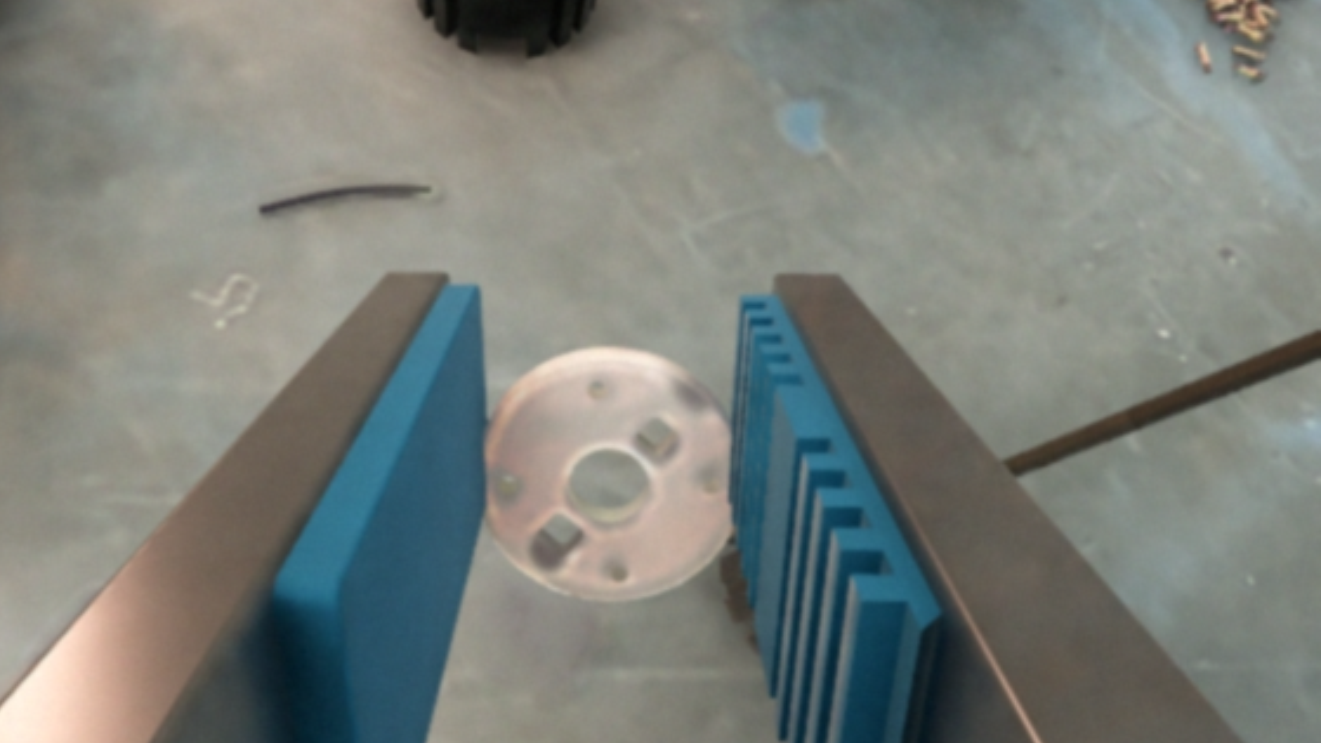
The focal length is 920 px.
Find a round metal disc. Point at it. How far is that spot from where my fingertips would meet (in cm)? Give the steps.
Where the fingertips would meet: pixel (609, 392), depth ≈ 8.6 cm
Round metal disc: pixel (536, 406), depth ≈ 8.4 cm
Forward = object depth - fingertip depth = 8.4 - 8.6 = -0.2 cm
Right of the fingertips ≈ -0.7 cm
Down from the fingertips ≈ 0.1 cm
Straight-line distance = sqrt(forward^2 + right^2 + down^2) = sqrt((-0.2)^2 + (-0.7)^2 + 0.1^2) = 0.7 cm
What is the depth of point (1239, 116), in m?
0.26
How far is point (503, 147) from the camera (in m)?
0.23
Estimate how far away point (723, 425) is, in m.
0.08
